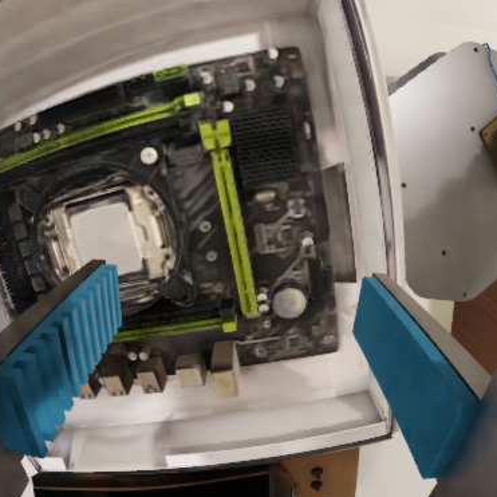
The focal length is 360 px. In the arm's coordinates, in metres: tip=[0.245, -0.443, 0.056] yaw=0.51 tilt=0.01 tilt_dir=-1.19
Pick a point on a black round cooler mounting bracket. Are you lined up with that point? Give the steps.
Black round cooler mounting bracket: pixel (36, 198)
Going straight down, the gripper lands at: (240, 210)
Error right in the picture ≈ -0.114 m
Error up in the picture ≈ 0.009 m
Picture right, in the arm's axes = (cos(yaw), sin(yaw)) = (cos(0.51), sin(0.51)) = (0.873, 0.488)
Picture up, in the arm's axes = (-sin(yaw), cos(yaw)) = (-0.488, 0.873)
Move = error right × picture right + error up × picture up = -0.114 × (0.873, 0.488) + 0.009 × (-0.488, 0.873) = (-0.104, -0.048) m
New position = tip + move = (0.245, -0.443) + (-0.104, -0.048) = (0.141, -0.491) m
Distance to move = √((-0.104)² + (-0.048)²) = 0.115 m
Lined up (within 0.02 m)? 0.115 ≥ 0.02, so no
